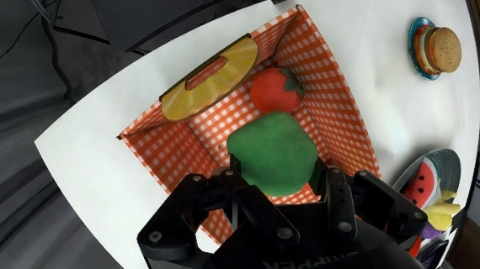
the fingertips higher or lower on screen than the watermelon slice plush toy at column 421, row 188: higher
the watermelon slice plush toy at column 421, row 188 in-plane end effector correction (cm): 26.4 right / 7.4 down
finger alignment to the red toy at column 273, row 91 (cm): 0.7 right / 4.9 up
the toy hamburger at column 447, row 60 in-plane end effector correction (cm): 25.4 right / 12.0 up
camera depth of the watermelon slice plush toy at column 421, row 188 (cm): 22.3
